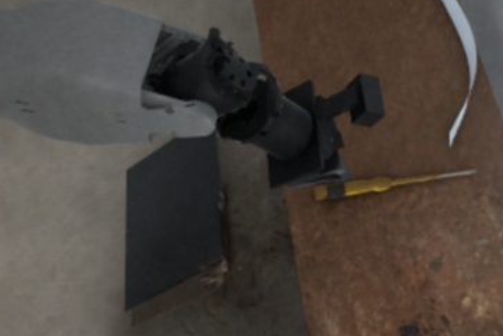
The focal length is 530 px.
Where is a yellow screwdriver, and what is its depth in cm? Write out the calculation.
Pixel: (377, 186)
Edges: (314, 193), (476, 170)
Size in pixels = sqrt((476 - 314)^2 + (193 - 170)^2) = 164 px
Physical size: about 21.0 cm
Distance = focal length * physical size / size in pixels = 530 * 21.0 / 164 = 67.9 cm
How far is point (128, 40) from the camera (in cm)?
42.6
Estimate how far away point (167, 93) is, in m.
0.44
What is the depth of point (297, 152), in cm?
52.9
